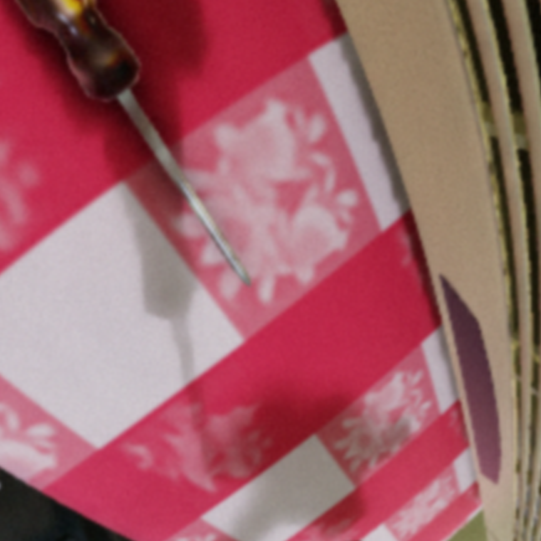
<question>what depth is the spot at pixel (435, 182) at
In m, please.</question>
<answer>0.138 m</answer>
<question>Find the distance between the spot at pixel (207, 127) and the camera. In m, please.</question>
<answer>0.179 m</answer>
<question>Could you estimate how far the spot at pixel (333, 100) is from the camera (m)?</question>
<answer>0.199 m</answer>
